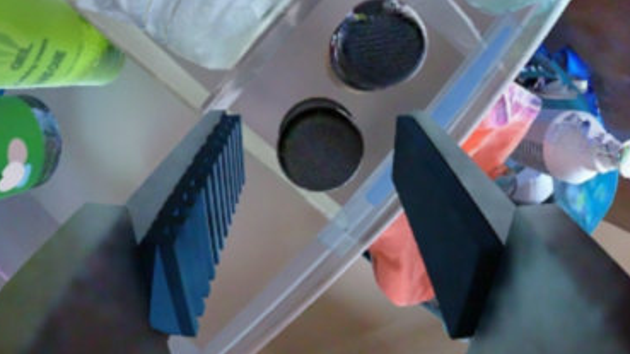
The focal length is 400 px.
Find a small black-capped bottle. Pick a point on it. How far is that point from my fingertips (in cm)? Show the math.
Where the fingertips would meet: at (317, 147), depth: about 8.8 cm
Small black-capped bottle: at (309, 144), depth: about 8.9 cm
Forward = object depth - fingertip depth = 8.9 - 8.8 = 0.1 cm
Right of the fingertips: about -0.2 cm
Down from the fingertips: about -0.1 cm
Distance = sqrt(forward^2 + right^2 + down^2) = sqrt(0.1^2 + (-0.2)^2 + (-0.1)^2) = 0.2 cm
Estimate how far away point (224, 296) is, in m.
0.151
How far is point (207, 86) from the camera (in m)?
0.146
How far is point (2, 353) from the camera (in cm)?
1.8
